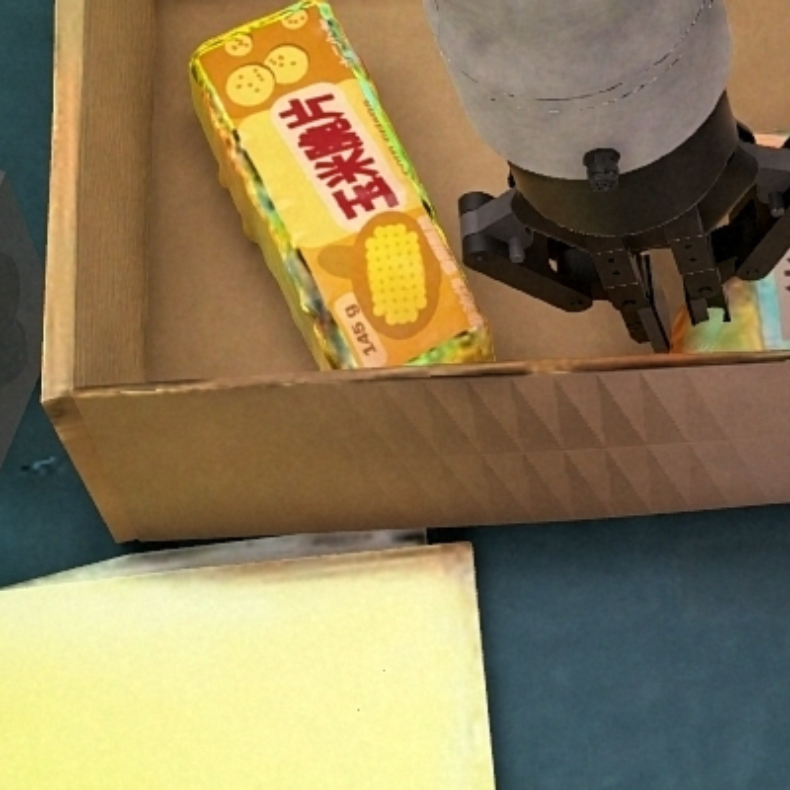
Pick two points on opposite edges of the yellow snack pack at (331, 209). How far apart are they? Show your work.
Actual size ≈ 6.8 cm
Endpoints: (258, 246), (414, 169)
Size in pixels = √((414 - 258)² + (246 - 169)²) = 174 px
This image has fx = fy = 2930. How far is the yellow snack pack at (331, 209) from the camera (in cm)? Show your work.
Distance = focal length × actual size / size in pixels = 2930 × 6.8 / 174 = 114.5 cm
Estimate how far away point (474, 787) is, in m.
1.014
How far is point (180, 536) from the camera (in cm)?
106.5
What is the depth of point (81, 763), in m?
1.021
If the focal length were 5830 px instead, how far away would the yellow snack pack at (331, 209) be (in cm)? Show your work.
Distance = focal length × actual size / size in pixels = 5830 × 6.8 / 174 = 227.8 cm
